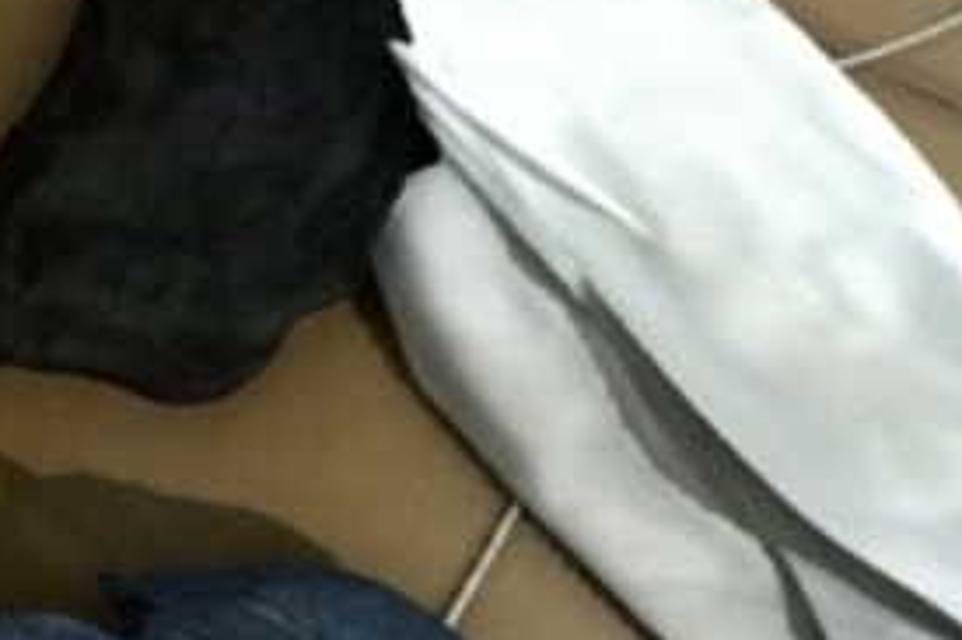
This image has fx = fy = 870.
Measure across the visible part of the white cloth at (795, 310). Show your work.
True span ≈ 18.7 cm
Endpoints: (560, 538), (936, 175)
Span in pixels = √((936 - 560)² + (538 - 175)²) = 523 px
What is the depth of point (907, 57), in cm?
46.3
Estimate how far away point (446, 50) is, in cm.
31.2
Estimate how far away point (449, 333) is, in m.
0.30
